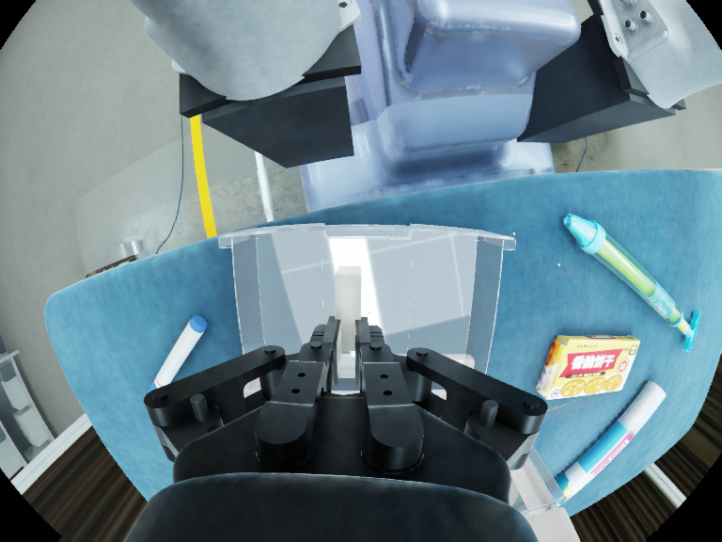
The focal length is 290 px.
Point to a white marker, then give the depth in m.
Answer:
(185, 345), 0.248 m

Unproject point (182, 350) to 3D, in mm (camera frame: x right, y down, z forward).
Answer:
(-180, 80, 249)

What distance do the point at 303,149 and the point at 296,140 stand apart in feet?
0.183

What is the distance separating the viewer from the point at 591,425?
297 millimetres

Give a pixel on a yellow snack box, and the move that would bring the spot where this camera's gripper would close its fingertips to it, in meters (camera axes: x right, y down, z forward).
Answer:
[580, 366], offset (0.252, 0.071, 0.095)

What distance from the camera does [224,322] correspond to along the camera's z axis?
26.2 cm

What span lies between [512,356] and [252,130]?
376mm

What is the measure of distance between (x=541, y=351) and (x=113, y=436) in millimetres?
644

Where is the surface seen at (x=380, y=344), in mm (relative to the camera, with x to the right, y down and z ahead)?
(8, 30, 115)

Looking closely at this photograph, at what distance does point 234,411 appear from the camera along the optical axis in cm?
8.8

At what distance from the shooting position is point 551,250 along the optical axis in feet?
0.808

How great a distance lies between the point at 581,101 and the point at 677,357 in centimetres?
47.5

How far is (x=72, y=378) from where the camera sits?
28.8cm

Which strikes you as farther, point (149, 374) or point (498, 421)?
point (149, 374)

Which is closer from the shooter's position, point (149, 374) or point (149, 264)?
point (149, 264)

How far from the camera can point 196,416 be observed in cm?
7.2

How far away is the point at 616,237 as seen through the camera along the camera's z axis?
242 mm

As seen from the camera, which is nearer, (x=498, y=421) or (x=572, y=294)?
(x=498, y=421)

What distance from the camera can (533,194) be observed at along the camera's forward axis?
0.236 m
